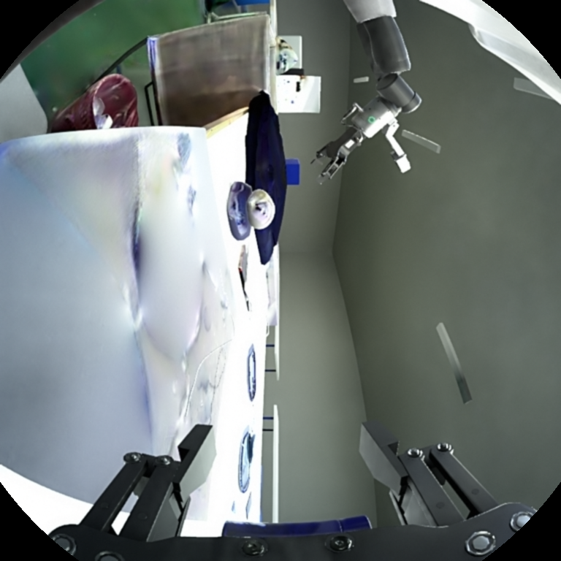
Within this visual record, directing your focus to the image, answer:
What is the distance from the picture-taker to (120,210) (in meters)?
0.105

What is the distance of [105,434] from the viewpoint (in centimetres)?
7.7

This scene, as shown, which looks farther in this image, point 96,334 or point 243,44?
point 243,44

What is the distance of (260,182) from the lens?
1.607 feet

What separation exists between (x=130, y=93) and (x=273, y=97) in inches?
30.73

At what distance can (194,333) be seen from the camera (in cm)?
22.1

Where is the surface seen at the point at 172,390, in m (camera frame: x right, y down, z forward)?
(-0.085, 0.086, 0.160)

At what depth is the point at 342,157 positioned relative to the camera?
0.450 metres

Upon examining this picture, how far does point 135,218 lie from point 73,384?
9.8cm

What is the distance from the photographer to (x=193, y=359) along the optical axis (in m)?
0.214

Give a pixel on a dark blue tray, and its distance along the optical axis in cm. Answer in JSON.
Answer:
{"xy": [250, 365], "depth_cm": 59.9}

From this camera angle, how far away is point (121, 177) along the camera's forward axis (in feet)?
0.335

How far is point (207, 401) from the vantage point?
23.8 centimetres

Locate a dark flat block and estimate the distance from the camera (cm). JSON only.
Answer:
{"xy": [242, 280], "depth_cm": 48.9}

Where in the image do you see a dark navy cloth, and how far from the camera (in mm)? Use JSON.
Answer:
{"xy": [269, 120], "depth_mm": 507}

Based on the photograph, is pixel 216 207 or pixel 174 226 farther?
pixel 216 207

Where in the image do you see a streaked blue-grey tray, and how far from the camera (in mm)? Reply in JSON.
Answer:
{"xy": [245, 467], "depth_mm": 418}

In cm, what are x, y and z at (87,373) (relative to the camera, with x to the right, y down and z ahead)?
(-8.7, 4.2, 7.6)

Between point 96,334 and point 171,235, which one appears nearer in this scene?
point 96,334

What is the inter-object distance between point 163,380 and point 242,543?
151mm

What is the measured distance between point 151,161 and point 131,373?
135 millimetres
